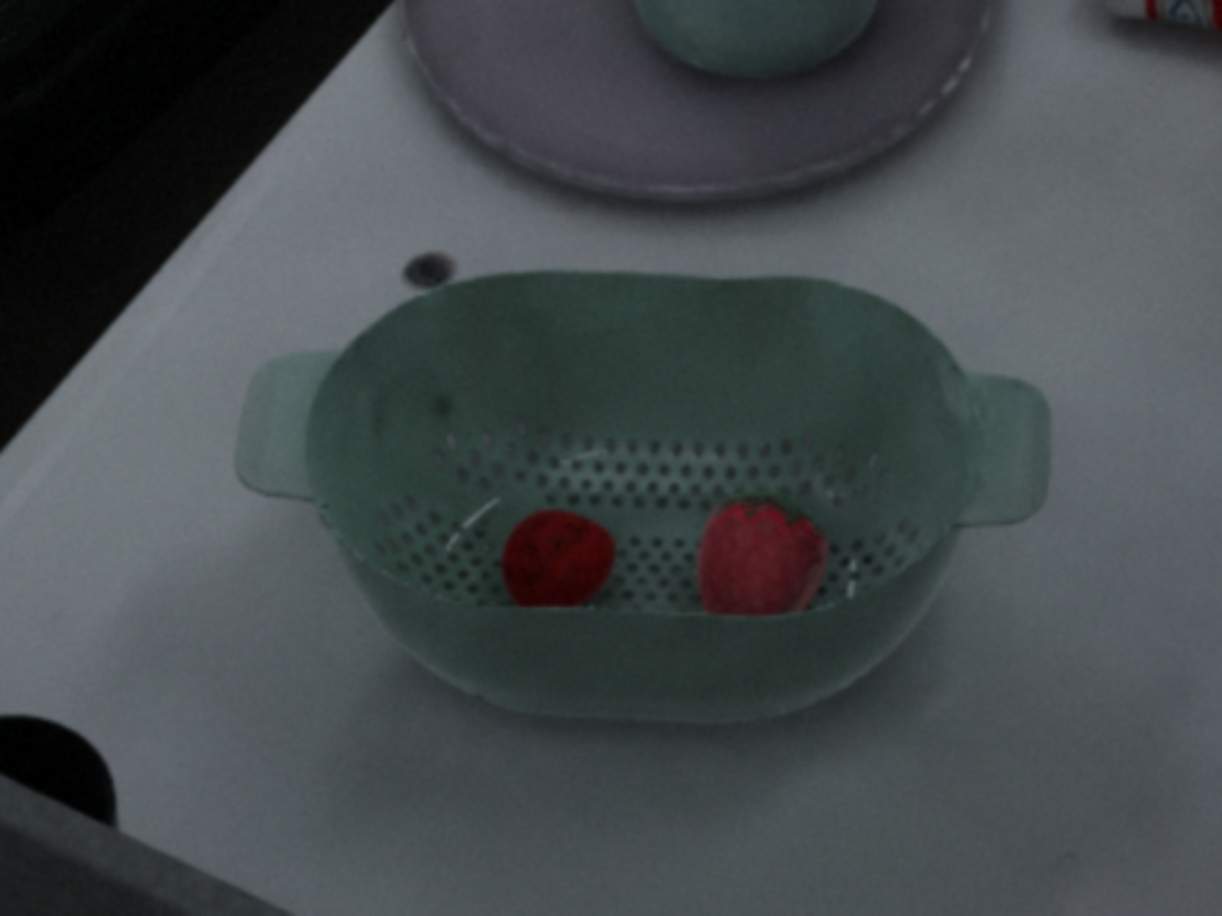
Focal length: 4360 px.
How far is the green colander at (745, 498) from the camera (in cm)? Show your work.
Physical size ≈ 30.3 cm
Edge pixels: (243, 483), (1039, 508)
Apparent size = √((1039 − 243)² + (508 − 483)²) = 796 px
Depth = focal length × physical size / apparent size = 4360 × 30.3 / 796 = 166.0 cm
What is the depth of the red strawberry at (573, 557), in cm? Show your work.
Physical size ≈ 4.5 cm
Edge pixels: (502, 557), (615, 557)
Apparent size = 615 − 502 = 113 px
Depth = focal length × physical size / apparent size = 4360 × 4.5 / 113 = 173.6 cm
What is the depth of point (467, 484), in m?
1.777
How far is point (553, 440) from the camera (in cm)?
178.7
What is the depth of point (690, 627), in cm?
162.0
